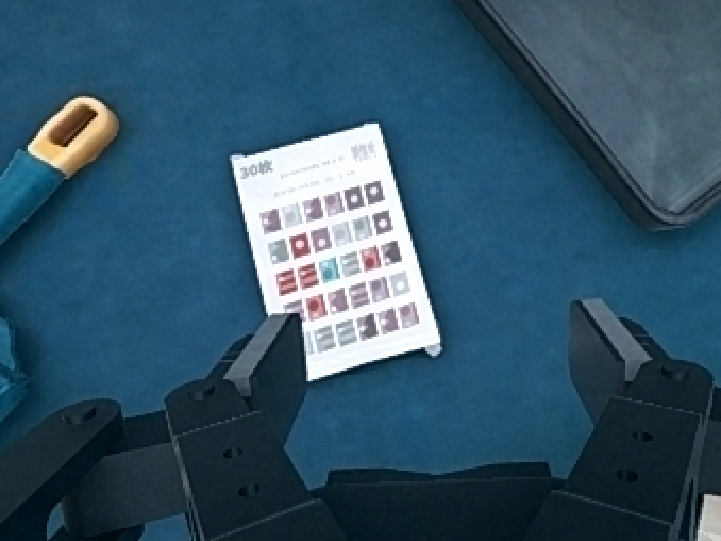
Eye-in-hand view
The axial distance from the jaws to the white box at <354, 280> is 0.206 meters.
The approach depth from the fingertips to the black tray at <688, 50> is about 0.287 meters.
The separation between the fingertips and the spot at <7, 45> measures 0.418 meters.
From the fingertips, the distance to the spot at <379, 329> comes to 0.211 meters.
For the arm to point straight at the black tray, its up/down shift in the gripper's own frame is 0.088 meters up.
